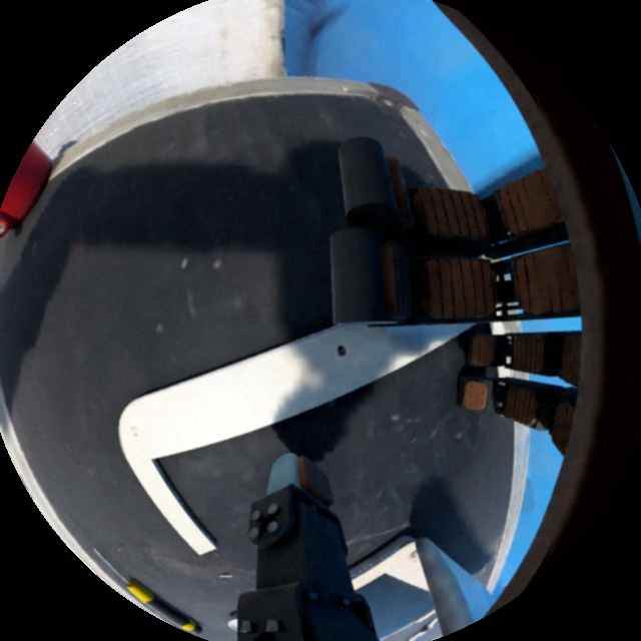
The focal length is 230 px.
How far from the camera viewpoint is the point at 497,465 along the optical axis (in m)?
0.14

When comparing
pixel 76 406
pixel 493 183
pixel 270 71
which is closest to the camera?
pixel 76 406

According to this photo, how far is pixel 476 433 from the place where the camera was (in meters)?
0.13

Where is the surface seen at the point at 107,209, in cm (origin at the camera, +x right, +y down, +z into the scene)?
(-13.0, -6.7, 8.9)

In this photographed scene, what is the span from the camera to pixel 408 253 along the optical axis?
7.3 centimetres

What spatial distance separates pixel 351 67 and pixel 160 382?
54.3 cm

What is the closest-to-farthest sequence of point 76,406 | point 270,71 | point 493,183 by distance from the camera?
point 76,406
point 270,71
point 493,183

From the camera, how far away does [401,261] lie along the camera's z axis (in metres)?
0.05

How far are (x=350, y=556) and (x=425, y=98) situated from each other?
1.582 ft

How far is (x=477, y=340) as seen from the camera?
0.12 m

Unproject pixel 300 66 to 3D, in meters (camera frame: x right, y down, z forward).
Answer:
(-0.053, -0.687, 0.360)

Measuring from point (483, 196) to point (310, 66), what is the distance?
21.49 inches

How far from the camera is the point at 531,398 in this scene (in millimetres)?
75

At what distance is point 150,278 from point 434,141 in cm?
24.4

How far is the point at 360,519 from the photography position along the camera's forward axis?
109 mm

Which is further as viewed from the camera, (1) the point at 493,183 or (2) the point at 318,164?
(1) the point at 493,183

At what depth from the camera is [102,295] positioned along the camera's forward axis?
8.7 centimetres

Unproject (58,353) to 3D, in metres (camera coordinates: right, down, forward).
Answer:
(-0.156, 0.019, 0.075)

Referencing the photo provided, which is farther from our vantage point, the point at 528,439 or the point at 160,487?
the point at 528,439

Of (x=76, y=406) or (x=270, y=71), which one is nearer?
(x=76, y=406)

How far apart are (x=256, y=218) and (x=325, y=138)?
0.265ft

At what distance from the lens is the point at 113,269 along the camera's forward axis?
0.293ft

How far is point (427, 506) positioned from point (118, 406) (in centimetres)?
20.8
